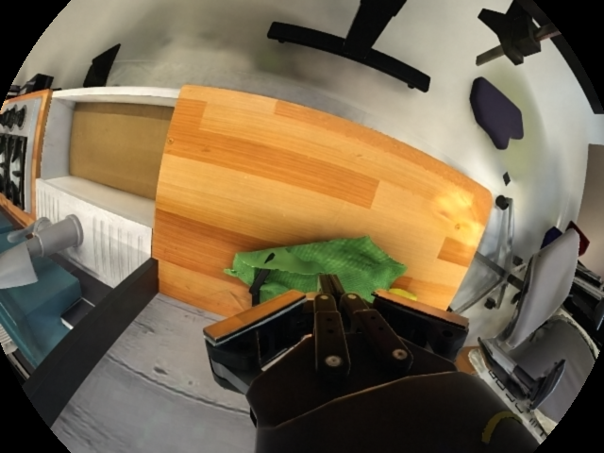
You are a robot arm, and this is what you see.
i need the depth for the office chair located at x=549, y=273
48.2 cm
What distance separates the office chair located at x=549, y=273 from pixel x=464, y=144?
67.2 cm
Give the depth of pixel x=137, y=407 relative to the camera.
9.8 cm
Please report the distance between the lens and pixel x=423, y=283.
24.2 cm
